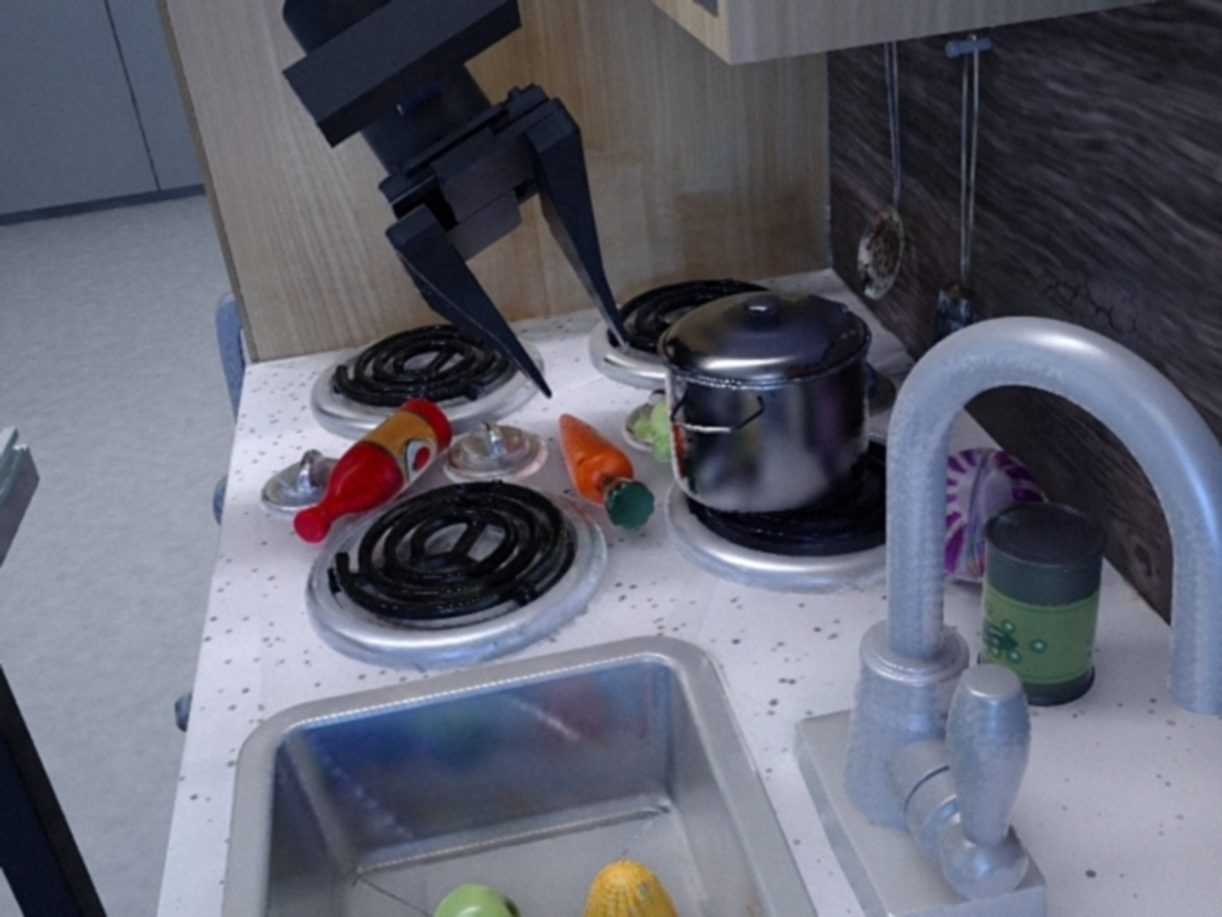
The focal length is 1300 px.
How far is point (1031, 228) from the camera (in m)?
0.561
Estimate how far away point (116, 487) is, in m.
1.983
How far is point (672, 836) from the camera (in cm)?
52.7
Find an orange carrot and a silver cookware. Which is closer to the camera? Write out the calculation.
Orange carrot: at (600, 467), depth ≈ 60.9 cm
Silver cookware: at (729, 339), depth ≈ 54.9 cm
Comparison: 54.9 < 60.9
Closer to the camera: silver cookware
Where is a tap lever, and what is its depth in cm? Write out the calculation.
Pixel: (974, 741)
Edge pixels: (946, 752), (1029, 758)
Size in the image = √((1029 - 946)² + (758 - 752)²) = 83 px
True size ≈ 2.1 cm
Depth = focal length · true size / size in the image = 1300 · 2.1 / 83 = 32.9 cm
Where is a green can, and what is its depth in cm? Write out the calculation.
Pixel: (1060, 548)
Edge pixels: (1036, 706), (1047, 501)
Size in the image = √((1047 - 1036)² + (706 - 501)²) = 205 px
True size ≈ 7.5 cm
Depth = focal length · true size / size in the image = 1300 · 7.5 / 205 = 47.6 cm
